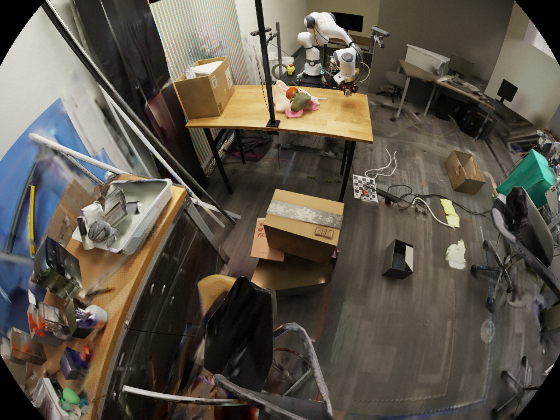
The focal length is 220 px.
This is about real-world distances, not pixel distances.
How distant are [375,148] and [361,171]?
1.516ft

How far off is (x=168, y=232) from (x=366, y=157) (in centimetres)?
212.0

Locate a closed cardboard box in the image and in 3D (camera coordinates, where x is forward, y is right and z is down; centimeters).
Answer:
(297,233), at (90.8, 7.5, 10.0)

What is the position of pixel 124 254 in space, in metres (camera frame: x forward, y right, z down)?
(0.727, -0.643, 0.185)

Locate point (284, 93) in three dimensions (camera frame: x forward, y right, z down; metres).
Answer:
(1.249, 0.030, -0.745)

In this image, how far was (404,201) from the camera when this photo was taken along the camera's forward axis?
1897mm

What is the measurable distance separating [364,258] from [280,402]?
4.341 feet

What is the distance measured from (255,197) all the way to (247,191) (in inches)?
4.58

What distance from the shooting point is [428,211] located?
5.953 feet

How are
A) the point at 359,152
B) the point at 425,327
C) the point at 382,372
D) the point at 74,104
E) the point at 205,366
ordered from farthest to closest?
the point at 359,152
the point at 425,327
the point at 382,372
the point at 74,104
the point at 205,366

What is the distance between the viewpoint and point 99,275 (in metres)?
0.67

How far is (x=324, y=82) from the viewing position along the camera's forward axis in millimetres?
1520

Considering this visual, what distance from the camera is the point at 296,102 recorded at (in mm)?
1177

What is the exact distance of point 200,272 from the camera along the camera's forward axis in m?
1.19

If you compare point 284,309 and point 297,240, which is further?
point 284,309

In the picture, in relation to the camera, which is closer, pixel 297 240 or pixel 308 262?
pixel 297 240

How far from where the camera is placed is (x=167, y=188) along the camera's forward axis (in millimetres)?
770

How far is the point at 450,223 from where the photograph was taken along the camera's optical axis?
1.70 meters
